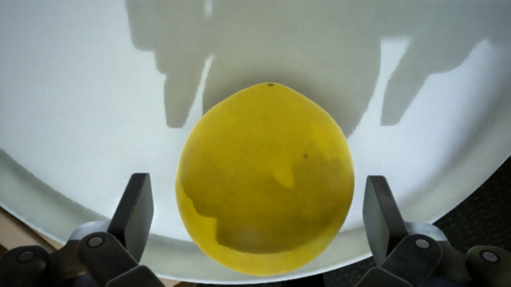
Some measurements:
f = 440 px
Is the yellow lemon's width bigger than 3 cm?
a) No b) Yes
b
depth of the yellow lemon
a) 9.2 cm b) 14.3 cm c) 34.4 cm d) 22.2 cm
b
